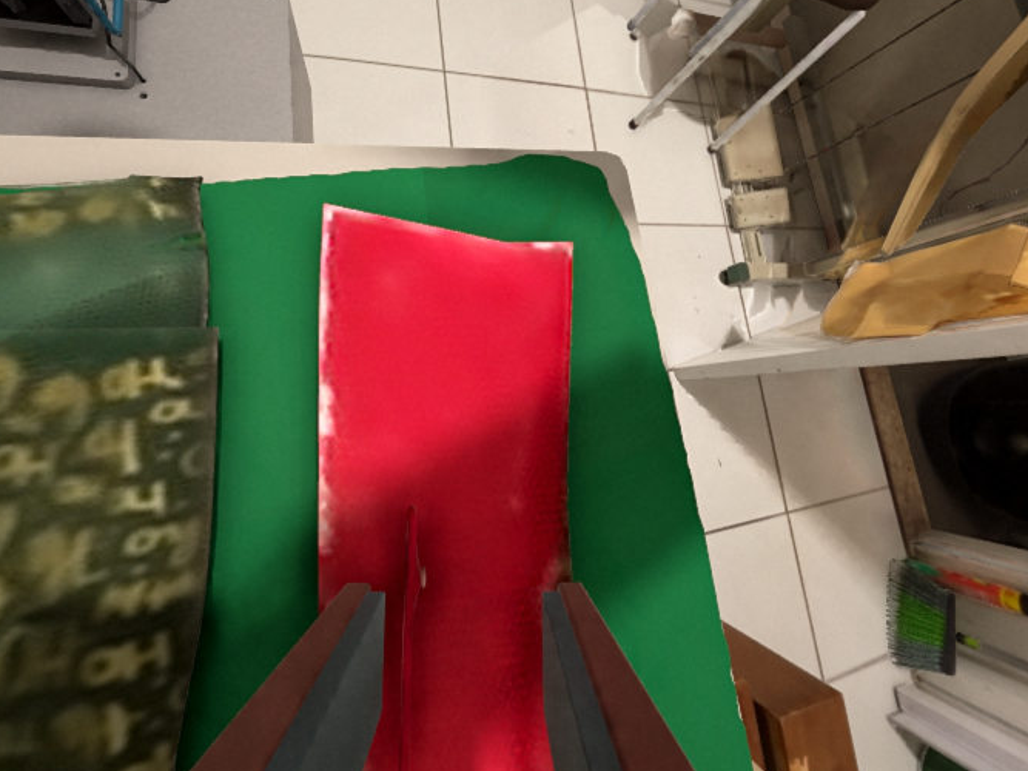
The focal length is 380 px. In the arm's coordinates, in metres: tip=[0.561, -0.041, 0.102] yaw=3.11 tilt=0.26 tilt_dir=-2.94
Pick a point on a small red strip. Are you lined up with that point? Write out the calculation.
Small red strip: at (412, 562)
Where the gripper would land: (441, 582)
Error right in the image ≈ -0.008 m
Error up in the image ≈ 0.009 m
Image right, in the arm's axes = (cos(yaw), sin(yaw)) = (cos(3.11), sin(3.11)) = (-1.000, 0.032)
Image up, in the arm's axes = (-sin(yaw), cos(yaw)) = (-0.032, -1.000)
Move = error right * image right + error up * image up = -0.008 * (-1.000, 0.032) + 0.009 * (-0.032, -1.000) = (0.008, -0.009) m
New position = tip + move = (0.561, -0.041) + (0.008, -0.009) = (0.569, -0.050) m
Distance to move = sqrt(0.008^2 + (-0.009)^2) = 0.012 m
Lined up (within 0.02 m)? 0.012 < 0.02, so yes
